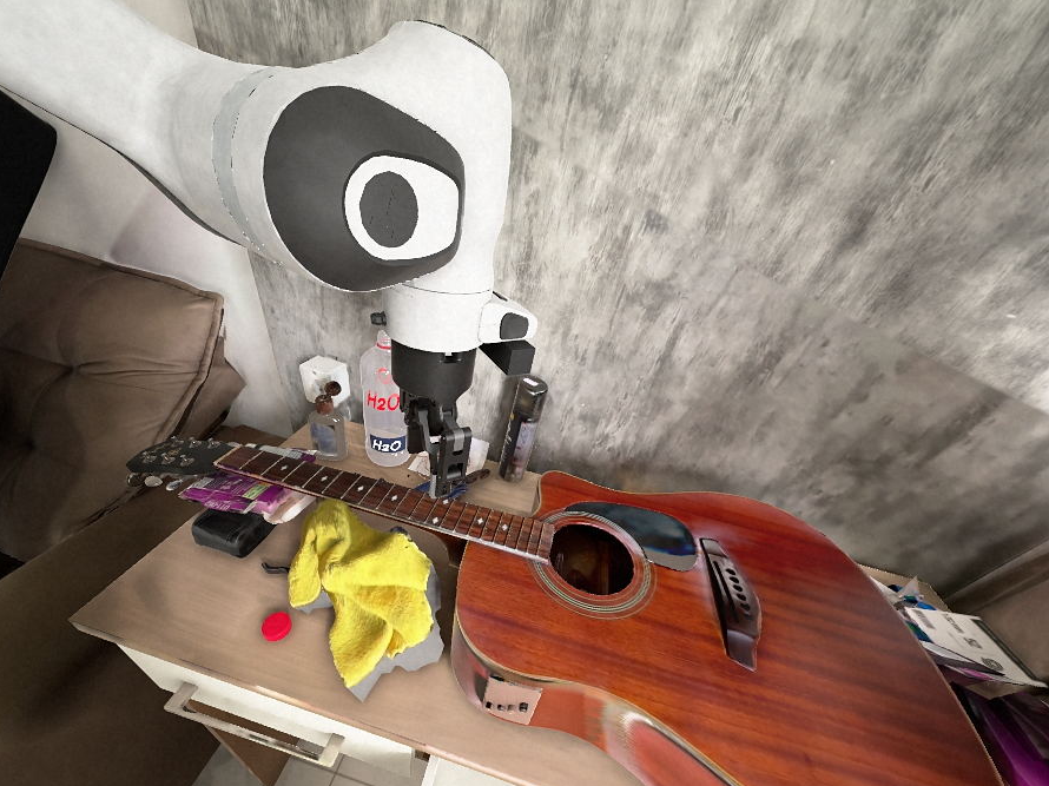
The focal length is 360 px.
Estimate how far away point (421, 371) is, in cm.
30.1
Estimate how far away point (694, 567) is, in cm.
43.9
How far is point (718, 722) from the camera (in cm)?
30.7
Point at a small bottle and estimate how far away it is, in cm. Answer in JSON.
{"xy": [329, 430], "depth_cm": 61.6}
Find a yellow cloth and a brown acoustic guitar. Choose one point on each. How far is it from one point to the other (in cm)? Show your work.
Yellow cloth: pixel (390, 627), depth ≈ 41.2 cm
Brown acoustic guitar: pixel (797, 780), depth ≈ 28.1 cm
Difference across the image ≈ 35.7 cm
Depth difference = 41.2 - 28.1 = 13.1 cm
Straight-line distance = √(difference across the image² + depth difference²) = √(35.7² + 13.1²) = 38.0 cm
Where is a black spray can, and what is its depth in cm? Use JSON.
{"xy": [515, 469], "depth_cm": 66.6}
